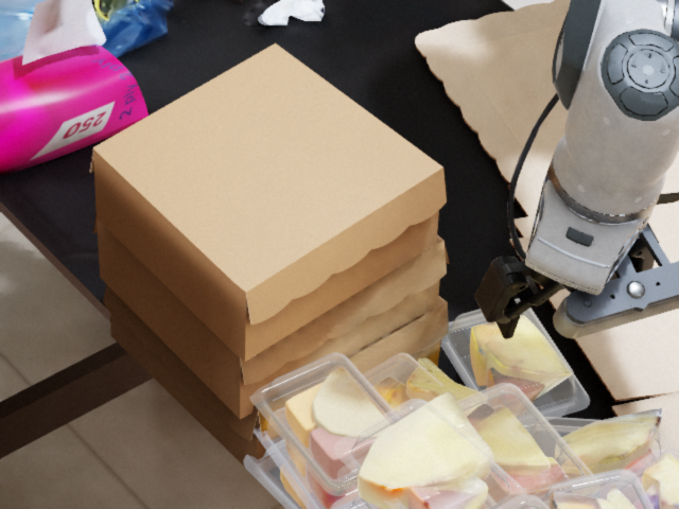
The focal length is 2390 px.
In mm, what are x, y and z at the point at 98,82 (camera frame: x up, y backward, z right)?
(166, -2295, -232)

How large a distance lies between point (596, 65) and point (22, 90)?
715mm

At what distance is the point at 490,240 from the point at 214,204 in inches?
16.44

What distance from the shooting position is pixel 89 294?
7.248 feet

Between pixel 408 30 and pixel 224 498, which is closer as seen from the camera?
pixel 408 30

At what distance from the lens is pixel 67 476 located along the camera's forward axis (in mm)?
3148

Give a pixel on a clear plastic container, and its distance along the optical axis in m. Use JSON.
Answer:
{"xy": [413, 438], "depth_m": 1.858}

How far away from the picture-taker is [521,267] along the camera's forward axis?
6.340ft

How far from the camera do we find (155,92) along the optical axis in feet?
7.844

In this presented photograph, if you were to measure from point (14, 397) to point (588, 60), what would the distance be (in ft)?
4.166

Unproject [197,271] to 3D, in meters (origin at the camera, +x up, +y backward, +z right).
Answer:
(-0.014, -1.899, -0.112)

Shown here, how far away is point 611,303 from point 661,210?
454 mm

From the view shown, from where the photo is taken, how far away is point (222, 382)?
196.9cm

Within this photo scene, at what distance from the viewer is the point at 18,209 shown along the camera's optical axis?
225.9 cm

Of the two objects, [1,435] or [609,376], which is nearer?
[609,376]

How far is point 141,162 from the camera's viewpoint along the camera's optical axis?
1.948 m

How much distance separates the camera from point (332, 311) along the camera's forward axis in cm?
196.2

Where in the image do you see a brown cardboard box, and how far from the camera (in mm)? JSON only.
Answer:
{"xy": [279, 177], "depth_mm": 1937}

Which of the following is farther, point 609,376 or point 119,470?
point 119,470
